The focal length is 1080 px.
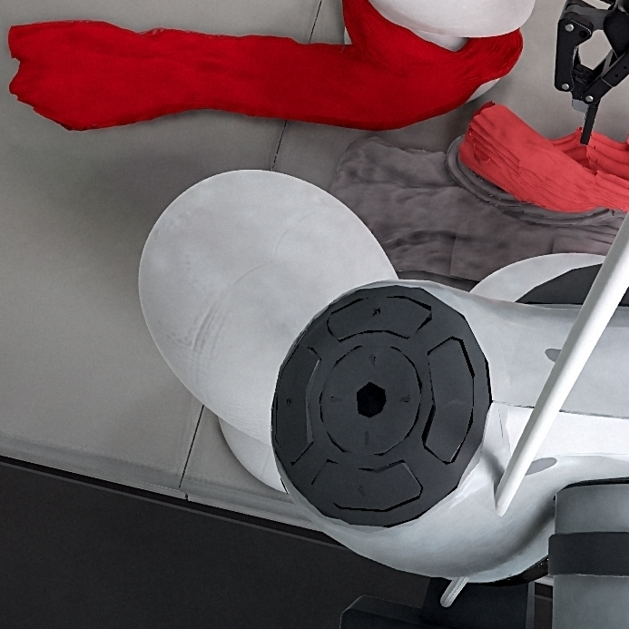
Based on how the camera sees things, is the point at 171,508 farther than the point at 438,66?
Yes

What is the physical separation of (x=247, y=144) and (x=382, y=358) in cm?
72.7

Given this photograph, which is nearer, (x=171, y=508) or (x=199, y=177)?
(x=199, y=177)

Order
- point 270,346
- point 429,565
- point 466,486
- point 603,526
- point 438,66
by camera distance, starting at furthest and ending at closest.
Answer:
point 438,66
point 270,346
point 429,565
point 603,526
point 466,486

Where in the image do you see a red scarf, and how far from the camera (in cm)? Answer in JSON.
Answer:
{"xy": [77, 97], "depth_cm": 101.4}

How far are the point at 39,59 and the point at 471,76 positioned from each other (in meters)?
0.412

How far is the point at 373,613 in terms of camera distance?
0.455 m

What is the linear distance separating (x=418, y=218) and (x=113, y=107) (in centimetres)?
30.6

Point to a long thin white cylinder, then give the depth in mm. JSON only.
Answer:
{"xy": [625, 250], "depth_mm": 146}

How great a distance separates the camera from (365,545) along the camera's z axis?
12.04 inches

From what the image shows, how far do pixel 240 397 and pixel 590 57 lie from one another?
21.37 inches

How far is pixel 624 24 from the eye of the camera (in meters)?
0.688

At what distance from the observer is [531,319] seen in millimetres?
303

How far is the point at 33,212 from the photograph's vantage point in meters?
0.984

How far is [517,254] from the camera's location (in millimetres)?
934

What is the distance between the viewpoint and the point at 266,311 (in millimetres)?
647

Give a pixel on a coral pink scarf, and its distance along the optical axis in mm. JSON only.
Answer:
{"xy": [574, 171], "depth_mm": 875}

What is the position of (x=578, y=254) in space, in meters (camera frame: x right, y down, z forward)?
(0.168, -0.038, 0.681)

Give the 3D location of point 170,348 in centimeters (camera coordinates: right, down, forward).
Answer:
(-9.2, 2.2, 69.2)

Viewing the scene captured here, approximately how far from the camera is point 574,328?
179 millimetres
